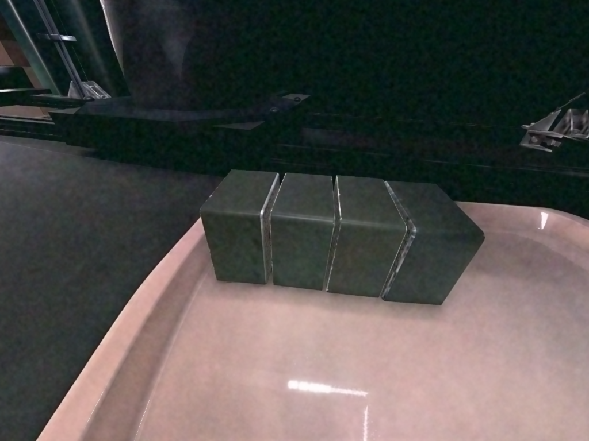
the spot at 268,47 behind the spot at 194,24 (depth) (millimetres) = 191
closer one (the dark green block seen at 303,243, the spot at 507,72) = dark green block seen at 303,243
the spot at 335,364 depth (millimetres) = 66
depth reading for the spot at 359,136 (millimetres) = 311
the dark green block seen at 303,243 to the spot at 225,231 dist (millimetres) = 27
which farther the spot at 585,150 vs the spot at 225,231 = spot at 585,150
